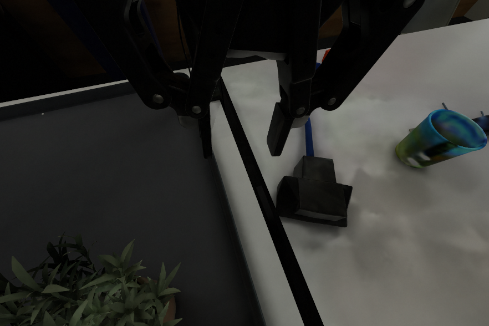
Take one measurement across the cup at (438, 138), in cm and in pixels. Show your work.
True span: about 7.5 cm
Edge pixels: (430, 112), (446, 160)
Span in pixels = sqrt((446 - 430)^2 + (160 - 112)^2) = 51 px
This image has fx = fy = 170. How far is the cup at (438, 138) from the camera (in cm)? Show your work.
Distance from the camera = focal length * true span / span in pixels = 170 * 7.5 / 51 = 25.0 cm
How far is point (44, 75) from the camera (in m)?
1.220
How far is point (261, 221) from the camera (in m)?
0.243
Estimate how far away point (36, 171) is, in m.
0.274
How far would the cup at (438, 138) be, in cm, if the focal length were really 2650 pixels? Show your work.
Distance from the camera = focal length * true span / span in pixels = 2650 * 7.5 / 51 = 389.7 cm
